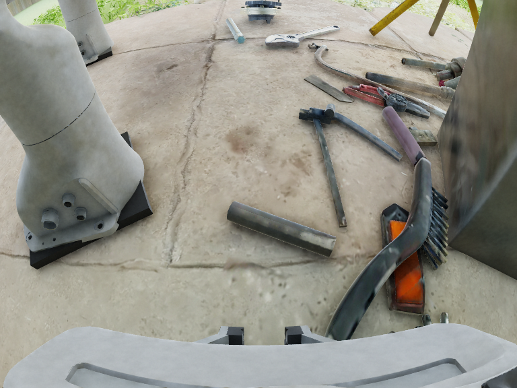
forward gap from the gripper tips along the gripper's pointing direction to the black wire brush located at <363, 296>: 82mm
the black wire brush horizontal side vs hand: right
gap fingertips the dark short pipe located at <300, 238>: 144mm
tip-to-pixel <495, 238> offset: 298mm right, 46mm up, 78mm forward
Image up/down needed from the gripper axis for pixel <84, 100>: up
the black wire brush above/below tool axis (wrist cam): 1mm up
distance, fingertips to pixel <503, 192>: 277mm
